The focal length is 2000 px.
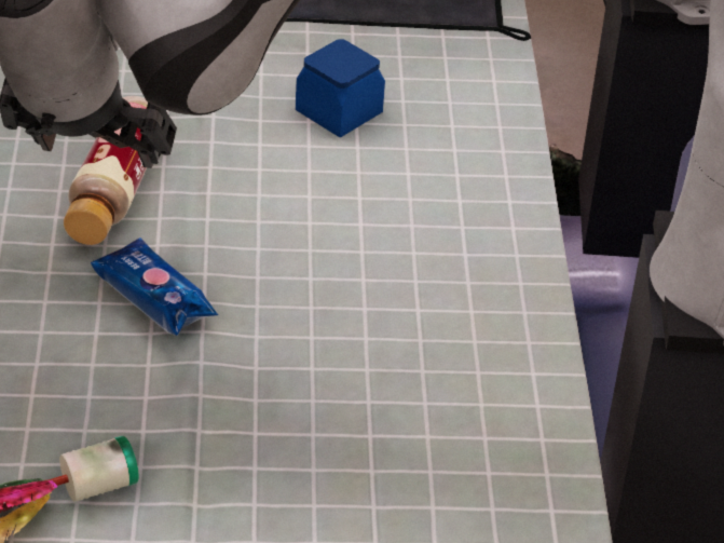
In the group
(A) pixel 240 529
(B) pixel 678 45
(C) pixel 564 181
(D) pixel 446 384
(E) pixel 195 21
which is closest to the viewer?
(E) pixel 195 21

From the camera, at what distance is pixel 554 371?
5.593ft

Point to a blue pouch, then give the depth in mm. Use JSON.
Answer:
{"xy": [151, 276], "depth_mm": 1717}

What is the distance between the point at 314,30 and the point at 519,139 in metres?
0.264

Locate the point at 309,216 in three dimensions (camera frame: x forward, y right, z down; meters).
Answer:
(1.842, -0.049, -0.051)

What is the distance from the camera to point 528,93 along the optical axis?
2005mm

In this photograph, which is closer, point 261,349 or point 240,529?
point 240,529

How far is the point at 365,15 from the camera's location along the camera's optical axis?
209.0 cm

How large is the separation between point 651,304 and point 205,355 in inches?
15.80

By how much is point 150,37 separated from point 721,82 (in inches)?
18.73

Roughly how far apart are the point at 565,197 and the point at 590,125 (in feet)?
1.342

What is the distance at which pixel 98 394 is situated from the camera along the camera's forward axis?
5.437ft

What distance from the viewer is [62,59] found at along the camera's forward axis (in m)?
1.501

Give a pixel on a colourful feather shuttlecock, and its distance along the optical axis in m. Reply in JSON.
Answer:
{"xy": [80, 470], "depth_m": 1.544}

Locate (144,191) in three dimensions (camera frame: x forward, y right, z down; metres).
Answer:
(1.857, -0.202, -0.074)

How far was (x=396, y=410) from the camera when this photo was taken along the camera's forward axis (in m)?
1.660

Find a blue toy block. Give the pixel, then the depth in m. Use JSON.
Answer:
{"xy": [355, 77], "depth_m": 1.907}

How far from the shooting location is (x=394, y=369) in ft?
5.566

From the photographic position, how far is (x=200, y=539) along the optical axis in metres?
1.544

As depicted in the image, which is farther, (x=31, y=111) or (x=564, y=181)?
(x=564, y=181)
